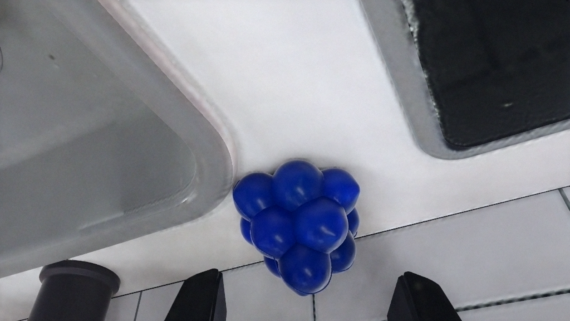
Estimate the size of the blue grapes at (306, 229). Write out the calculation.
Actual size ≈ 4.1 cm
Edge pixels: (285, 162), (325, 287)
Apparent size = √((325 - 285)² + (287 - 162)²) = 131 px
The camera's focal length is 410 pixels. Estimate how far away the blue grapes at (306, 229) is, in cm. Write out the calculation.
Depth = focal length × actual size / apparent size = 410 × 4.1 / 131 = 12.8 cm
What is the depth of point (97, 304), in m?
0.189
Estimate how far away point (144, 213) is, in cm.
15.6
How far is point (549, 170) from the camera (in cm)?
14.2
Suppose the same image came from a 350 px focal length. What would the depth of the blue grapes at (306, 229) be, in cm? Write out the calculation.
Depth = focal length × actual size / apparent size = 350 × 4.1 / 131 = 11.0 cm
